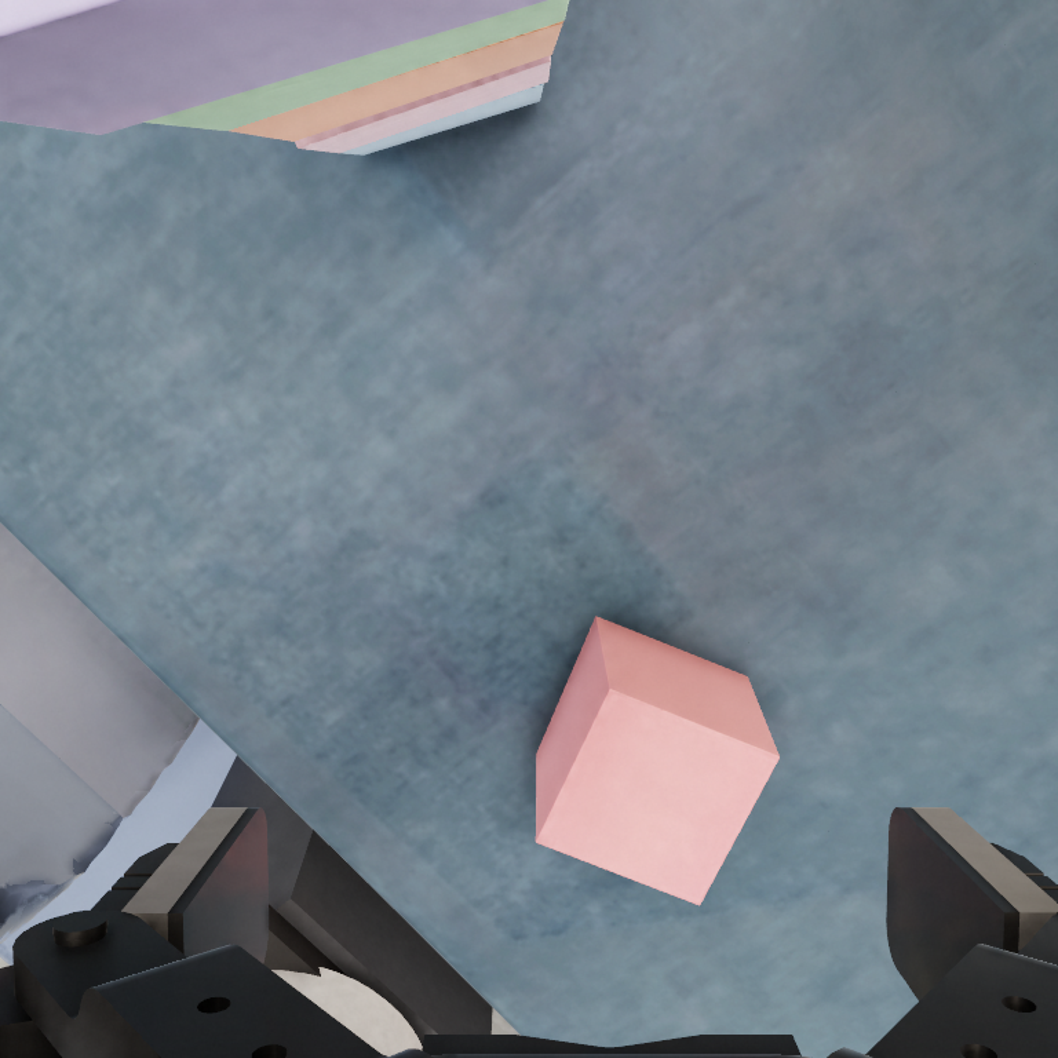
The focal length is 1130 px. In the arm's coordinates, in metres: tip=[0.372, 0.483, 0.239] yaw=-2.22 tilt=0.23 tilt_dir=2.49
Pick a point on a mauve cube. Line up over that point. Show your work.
Mauve cube: at (389, 119)
Where the gripper would land: (547, 411)
Gap right in the picture ~ -0.044 m
Gap up in the picture ~ 0.106 m
Picture right, in the arm's axes = (cos(yaw), sin(yaw)) = (cos(-2.22), sin(-2.22)) = (-0.605, -0.797)
Picture up, in the arm's axes = (-sin(yaw), cos(yaw)) = (0.797, -0.605)
Move = gap right * picture right + gap up * picture up = -0.044 * (-0.605, -0.797) + 0.106 * (0.797, -0.605) = (0.111, -0.029) m
Goal = tip + move = (0.372, 0.483) + (0.111, -0.029) = (0.483, 0.454) m
Distance to move = sqrt(0.111**2 + (-0.029)**2) = 0.115 m
Lined up to begin with (within 0.02 m)? 0.115 >= 0.02, so no
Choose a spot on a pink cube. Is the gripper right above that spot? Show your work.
Pink cube: at (668, 799)
Where the gripper would land: (547, 411)
Gap right in the picture ~ 0.046 m
Gap up in the picture ~ -0.135 m
Picture right, in the arm's axes = (cos(yaw), sin(yaw)) = (cos(-2.22), sin(-2.22)) = (-0.605, -0.797)
Picture up, in the arm's axes = (-sin(yaw), cos(yaw)) = (0.797, -0.605)
Move = gap right * picture right + gap up * picture up = 0.046 * (-0.605, -0.797) + (-0.135) * (0.797, -0.605) = (-0.135, 0.045) m
Goal = tip + move = (0.372, 0.483) + (-0.135, 0.045) = (0.237, 0.528) m
Distance to move = sqrt((-0.135)**2 + 0.045**2) = 0.142 m
Lined up (within 0.02 m)? 0.142 >= 0.02, so no
